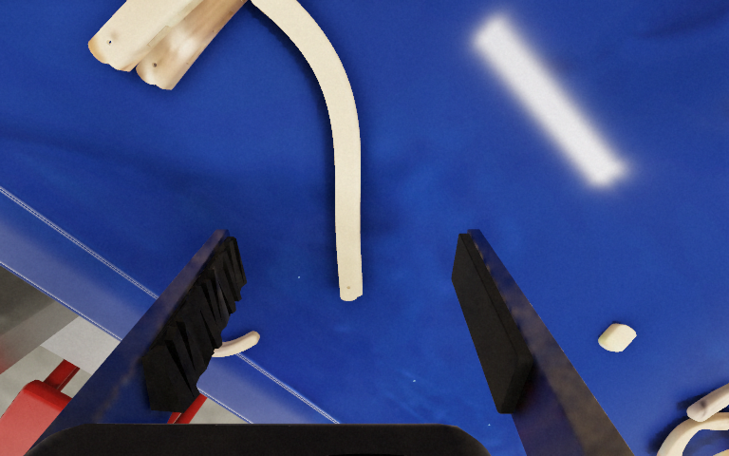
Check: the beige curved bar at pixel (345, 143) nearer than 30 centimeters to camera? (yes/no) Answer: yes
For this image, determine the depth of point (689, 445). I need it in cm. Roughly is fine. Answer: about 20 centimeters
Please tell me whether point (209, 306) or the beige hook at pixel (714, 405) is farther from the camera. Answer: the beige hook at pixel (714, 405)
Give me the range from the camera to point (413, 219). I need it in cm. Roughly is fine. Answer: about 15 centimeters
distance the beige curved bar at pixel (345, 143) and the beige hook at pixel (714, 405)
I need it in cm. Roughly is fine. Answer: about 24 centimeters
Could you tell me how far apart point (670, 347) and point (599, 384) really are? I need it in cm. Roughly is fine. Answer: about 4 centimeters
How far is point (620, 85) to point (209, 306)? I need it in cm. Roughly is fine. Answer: about 17 centimeters
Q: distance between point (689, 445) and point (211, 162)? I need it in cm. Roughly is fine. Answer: about 31 centimeters
